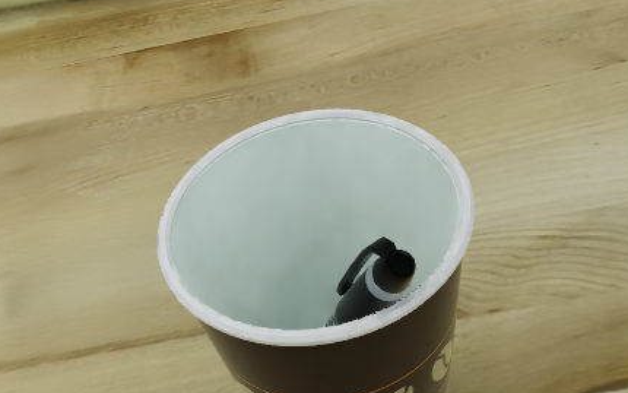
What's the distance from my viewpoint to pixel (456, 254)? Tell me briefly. Looking through the camera, pixel (456, 254) is about 0.283 meters away.
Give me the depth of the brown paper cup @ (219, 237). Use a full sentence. From the look of it, the brown paper cup @ (219, 237) is 0.337 meters from the camera.
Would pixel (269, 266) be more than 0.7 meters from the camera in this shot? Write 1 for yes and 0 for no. 0
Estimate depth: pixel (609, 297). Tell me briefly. Measured from the camera, pixel (609, 297) is 0.401 meters away.
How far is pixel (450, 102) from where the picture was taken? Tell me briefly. The camera is separated from pixel (450, 102) by 0.493 meters.
